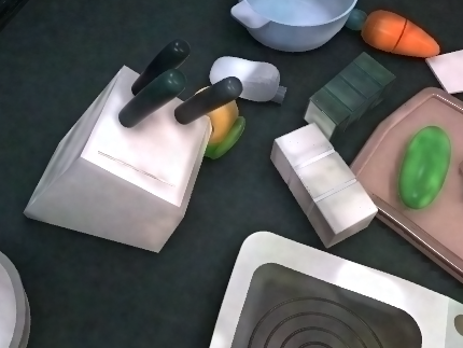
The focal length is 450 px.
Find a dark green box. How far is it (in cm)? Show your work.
Pixel: (334, 98)
Endpoints: (332, 78), (364, 115)
Size in the image = √((364 − 332)² + (115 − 78)²) = 49 px
Real size ≈ 4.7 cm
Depth = focal length × real size / size in the image = 450 × 4.7 / 49 = 43.2 cm
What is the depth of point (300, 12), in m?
0.52
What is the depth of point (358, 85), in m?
0.42
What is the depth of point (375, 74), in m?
0.42
